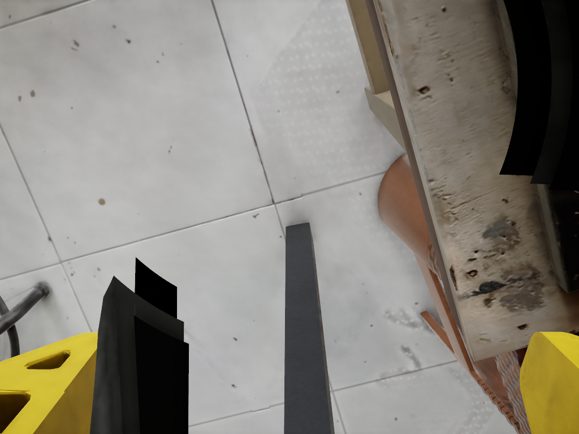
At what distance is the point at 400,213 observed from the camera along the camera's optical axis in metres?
0.932

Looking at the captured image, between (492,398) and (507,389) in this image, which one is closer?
(507,389)

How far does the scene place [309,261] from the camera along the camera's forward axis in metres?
0.888

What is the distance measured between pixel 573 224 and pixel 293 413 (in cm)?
32.8

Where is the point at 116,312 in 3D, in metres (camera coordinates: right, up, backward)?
(-0.005, -0.003, -0.017)

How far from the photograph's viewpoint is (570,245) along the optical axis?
0.339 m

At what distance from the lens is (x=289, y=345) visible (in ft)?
2.223

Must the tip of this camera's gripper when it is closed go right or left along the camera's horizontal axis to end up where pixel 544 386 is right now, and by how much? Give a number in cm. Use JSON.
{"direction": "right", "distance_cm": 3.7}

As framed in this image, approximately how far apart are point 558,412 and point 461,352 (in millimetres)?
841

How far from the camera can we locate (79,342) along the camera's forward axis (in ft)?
0.327

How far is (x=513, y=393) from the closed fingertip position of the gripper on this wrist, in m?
0.663

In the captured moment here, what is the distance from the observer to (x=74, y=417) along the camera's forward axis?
0.089 m

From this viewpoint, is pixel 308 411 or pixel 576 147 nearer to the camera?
pixel 576 147

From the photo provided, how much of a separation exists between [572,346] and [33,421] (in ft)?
0.268

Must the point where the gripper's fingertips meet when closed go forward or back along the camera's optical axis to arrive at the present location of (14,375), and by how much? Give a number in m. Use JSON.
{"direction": "back", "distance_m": 0.020}

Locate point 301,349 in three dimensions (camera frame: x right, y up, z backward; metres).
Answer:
(0.013, -0.146, -0.665)

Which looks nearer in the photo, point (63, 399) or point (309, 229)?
point (63, 399)

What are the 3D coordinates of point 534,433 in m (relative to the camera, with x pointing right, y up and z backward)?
(0.043, -0.039, -0.107)

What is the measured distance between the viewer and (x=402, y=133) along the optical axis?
0.387 m

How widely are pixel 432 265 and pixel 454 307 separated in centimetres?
40.8

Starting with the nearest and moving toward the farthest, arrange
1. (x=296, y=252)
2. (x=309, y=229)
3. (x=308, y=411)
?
(x=308, y=411)
(x=296, y=252)
(x=309, y=229)

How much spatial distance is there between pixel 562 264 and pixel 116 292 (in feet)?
1.193

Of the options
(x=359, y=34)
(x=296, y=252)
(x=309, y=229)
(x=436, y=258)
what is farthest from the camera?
(x=309, y=229)

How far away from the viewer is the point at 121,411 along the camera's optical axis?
0.018 m

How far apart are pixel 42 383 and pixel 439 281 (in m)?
0.804

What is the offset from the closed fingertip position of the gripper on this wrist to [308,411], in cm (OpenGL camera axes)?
(1.1, -15.6, -45.1)

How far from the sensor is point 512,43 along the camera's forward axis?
0.305 meters
